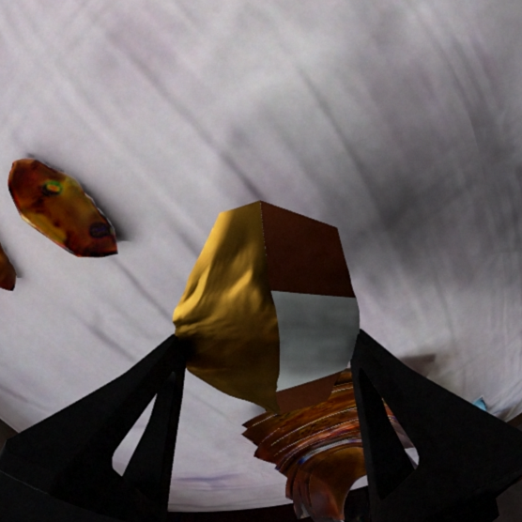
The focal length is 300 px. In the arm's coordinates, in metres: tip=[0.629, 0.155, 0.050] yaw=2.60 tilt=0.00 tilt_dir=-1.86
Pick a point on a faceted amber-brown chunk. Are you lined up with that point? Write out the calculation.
Faceted amber-brown chunk: pixel (34, 201)
Going straight down, the gripper lands at: (266, 254)
Offset right in the picture ≈ -0.125 m
Offset up in the picture ≈ 0.051 m
Picture right, in the arm's axes = (cos(yaw), sin(yaw)) = (cos(2.60), sin(2.60)) = (-0.857, 0.516)
Picture up, in the arm's axes = (-sin(yaw), cos(yaw)) = (-0.516, -0.857)
Move = offset right × picture right + offset up × picture up = -0.125 × (-0.857, 0.516) + 0.051 × (-0.516, -0.857) = (0.081, -0.108) m
New position = tip + move = (0.629, 0.155) + (0.081, -0.108) = (0.710, 0.047) m
Distance to move = √(0.081² + (-0.108)²) = 0.135 m
Lined up (within 0.02 m)? 0.135 ≥ 0.02, so no
